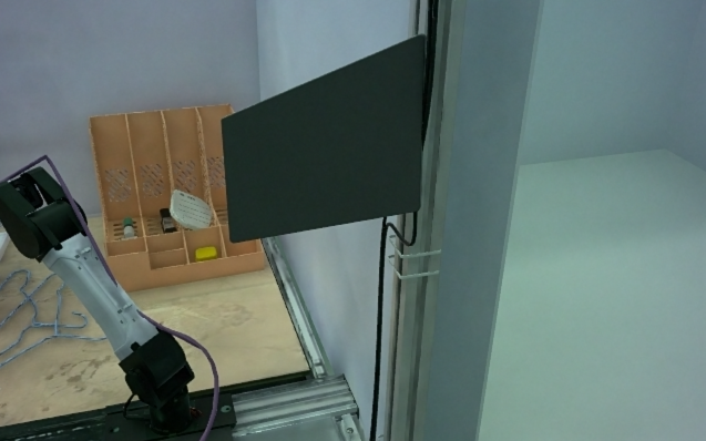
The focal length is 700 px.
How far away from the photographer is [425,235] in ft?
2.430

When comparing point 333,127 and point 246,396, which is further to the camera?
point 246,396

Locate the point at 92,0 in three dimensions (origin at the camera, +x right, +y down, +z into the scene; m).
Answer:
(-0.574, -0.485, 1.538)

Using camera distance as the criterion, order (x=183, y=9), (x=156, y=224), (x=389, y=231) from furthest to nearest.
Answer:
(x=156, y=224) → (x=183, y=9) → (x=389, y=231)

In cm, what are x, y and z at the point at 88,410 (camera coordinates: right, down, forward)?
(-44.0, 31.6, 116.0)

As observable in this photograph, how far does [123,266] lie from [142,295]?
73 mm

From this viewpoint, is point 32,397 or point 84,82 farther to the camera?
point 84,82

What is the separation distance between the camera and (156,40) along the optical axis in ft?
5.309

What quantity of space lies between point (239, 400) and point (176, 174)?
0.711 metres

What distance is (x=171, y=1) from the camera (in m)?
1.588

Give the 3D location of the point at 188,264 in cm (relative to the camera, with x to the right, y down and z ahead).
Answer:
(-34.7, 9.3, 147.5)

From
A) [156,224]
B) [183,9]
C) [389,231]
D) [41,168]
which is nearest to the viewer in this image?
[389,231]

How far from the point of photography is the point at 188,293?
1.463 meters

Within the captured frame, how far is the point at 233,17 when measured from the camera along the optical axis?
5.398 ft

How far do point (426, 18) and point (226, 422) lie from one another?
0.751m

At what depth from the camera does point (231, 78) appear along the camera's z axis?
171.2 centimetres

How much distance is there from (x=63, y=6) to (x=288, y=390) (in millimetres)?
976

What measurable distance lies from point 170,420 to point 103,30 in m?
0.935

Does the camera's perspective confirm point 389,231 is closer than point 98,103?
Yes

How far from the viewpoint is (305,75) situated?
125.5 cm

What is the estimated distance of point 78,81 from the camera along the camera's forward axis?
5.278 feet

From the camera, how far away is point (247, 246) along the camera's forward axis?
157.7 centimetres

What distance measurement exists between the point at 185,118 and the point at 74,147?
28.1 centimetres
